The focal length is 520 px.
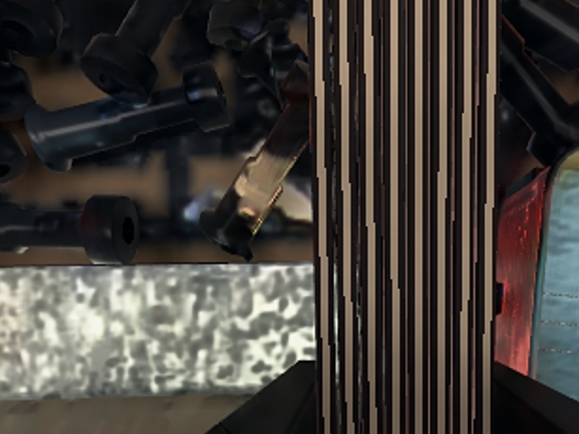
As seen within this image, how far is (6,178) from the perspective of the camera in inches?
8.61

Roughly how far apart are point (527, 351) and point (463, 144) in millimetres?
87

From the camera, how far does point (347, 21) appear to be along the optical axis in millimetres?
86

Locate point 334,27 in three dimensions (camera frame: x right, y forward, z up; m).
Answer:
(0.008, 0.086, 0.029)

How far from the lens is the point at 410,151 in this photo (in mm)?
85

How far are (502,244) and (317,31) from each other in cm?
12.5

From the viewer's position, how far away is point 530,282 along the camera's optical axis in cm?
14.8

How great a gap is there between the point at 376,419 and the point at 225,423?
0.03 metres

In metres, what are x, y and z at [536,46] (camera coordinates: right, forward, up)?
(0.088, 0.184, 0.059)

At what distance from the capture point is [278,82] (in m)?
0.20

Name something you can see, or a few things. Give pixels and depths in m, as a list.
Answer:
- thin dark rod (347, 151): 0.086 m

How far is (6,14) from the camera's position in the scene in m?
0.19

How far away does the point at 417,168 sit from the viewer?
3.32 inches

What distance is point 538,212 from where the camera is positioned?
150 millimetres
